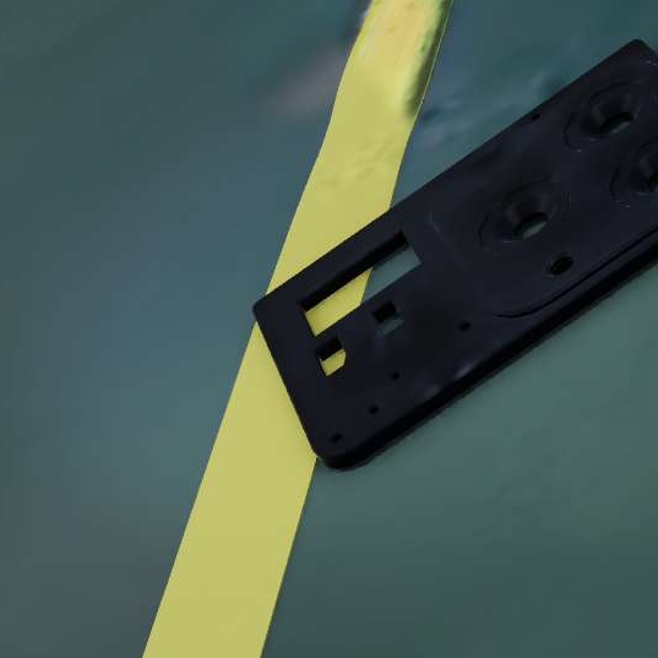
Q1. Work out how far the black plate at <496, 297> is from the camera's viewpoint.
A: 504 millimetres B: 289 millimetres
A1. B: 289 millimetres

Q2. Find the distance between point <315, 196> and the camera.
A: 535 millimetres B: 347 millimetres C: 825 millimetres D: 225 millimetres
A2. B: 347 millimetres

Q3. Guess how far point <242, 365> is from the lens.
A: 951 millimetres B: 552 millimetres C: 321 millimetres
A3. C: 321 millimetres

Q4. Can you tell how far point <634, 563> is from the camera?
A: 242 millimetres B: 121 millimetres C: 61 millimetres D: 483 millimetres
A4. A: 242 millimetres

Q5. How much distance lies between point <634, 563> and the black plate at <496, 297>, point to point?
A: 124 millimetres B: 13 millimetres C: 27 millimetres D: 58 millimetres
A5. D: 58 millimetres

